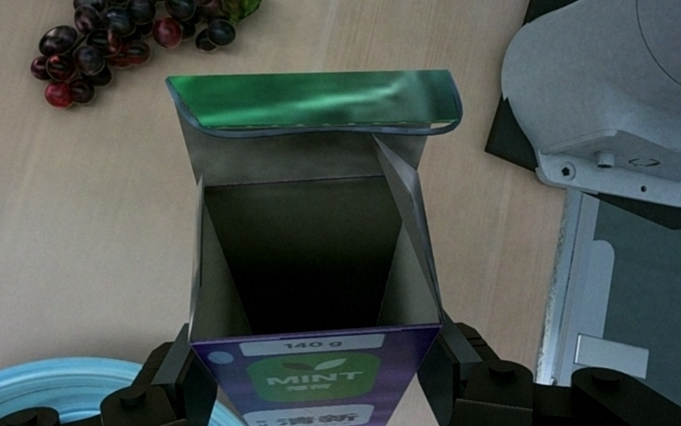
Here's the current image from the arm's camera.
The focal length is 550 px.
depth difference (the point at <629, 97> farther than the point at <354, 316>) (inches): 6
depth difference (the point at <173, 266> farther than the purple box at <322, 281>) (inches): 9
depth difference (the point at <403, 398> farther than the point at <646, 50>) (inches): 4
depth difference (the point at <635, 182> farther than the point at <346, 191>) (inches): 14
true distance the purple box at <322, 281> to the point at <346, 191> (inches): 2
